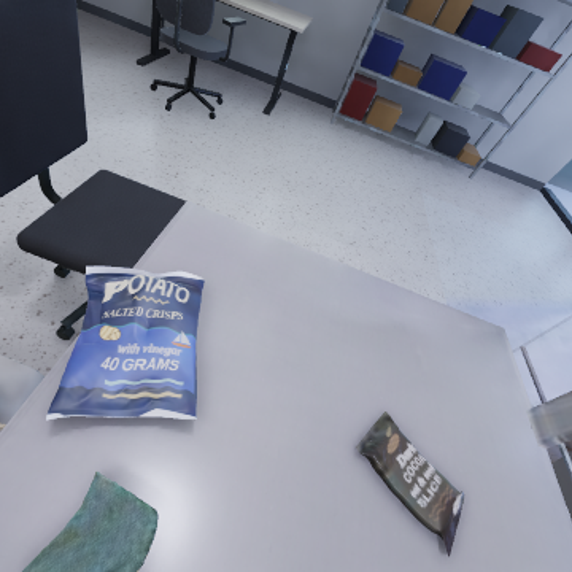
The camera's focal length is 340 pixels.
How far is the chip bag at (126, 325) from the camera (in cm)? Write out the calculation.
Physical span ~ 17.6 cm
Endpoints: (121, 417), (130, 268)
Span in the image = sqrt((130 - 121)**2 + (417 - 268)**2) = 149 px
Distance = focal length * physical span / span in the image = 340 * 17.6 / 149 = 40.2 cm
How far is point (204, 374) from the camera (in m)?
0.406
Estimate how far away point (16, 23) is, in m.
0.746
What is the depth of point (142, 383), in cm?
34.5
